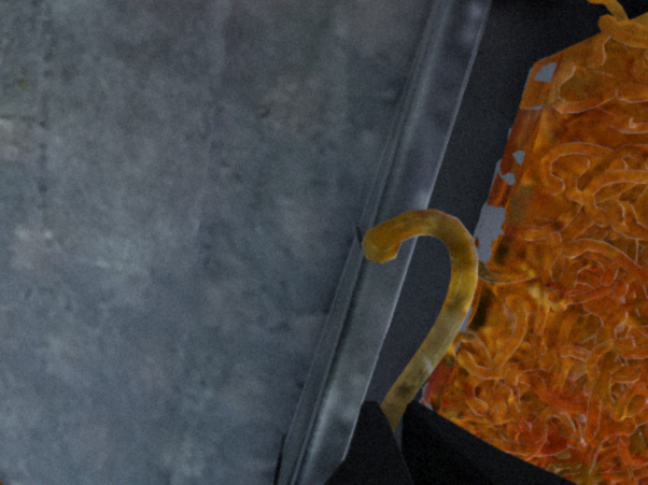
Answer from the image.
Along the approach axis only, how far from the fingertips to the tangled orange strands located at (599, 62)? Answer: About 7.9 centimetres.
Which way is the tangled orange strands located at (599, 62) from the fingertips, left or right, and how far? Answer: Probably 8.7 centimetres to the right.
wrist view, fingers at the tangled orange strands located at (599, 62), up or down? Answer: Head up to aim at the tangled orange strands located at (599, 62).
